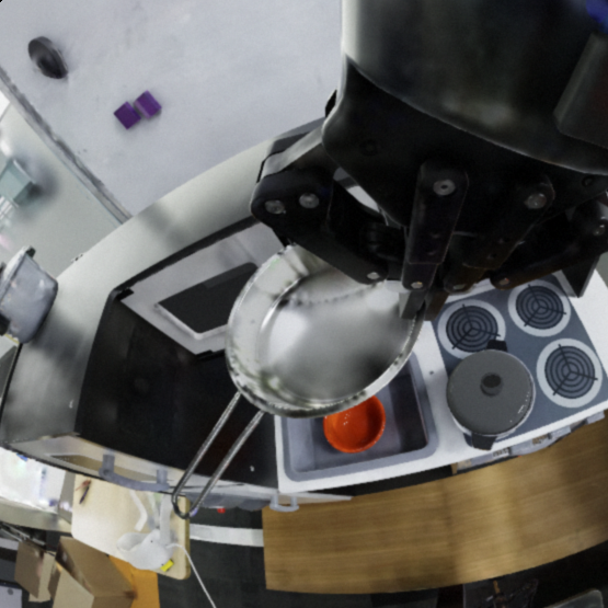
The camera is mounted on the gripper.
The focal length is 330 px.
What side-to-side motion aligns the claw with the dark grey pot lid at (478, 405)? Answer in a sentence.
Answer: With respect to the gripper tips, the lateral displacement of the dark grey pot lid at (478, 405) is 13.0 cm to the right.
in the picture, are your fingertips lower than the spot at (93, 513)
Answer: No.
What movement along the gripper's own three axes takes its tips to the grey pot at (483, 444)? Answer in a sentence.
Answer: My fingers reach the grey pot at (483, 444) once I move 13.9 cm to the right, 8.1 cm down and 25.1 cm forward.
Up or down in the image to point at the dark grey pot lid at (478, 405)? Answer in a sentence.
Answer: Seen from the hand camera, aiming at the dark grey pot lid at (478, 405) calls for a shift down.
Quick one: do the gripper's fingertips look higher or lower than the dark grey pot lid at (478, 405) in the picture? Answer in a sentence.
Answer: In the picture, the gripper's fingertips appear higher than the dark grey pot lid at (478, 405).
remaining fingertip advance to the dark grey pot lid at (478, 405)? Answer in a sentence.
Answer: Moving straight along its axis, the tool tip reaches the level of the dark grey pot lid at (478, 405) after 24.1 cm.
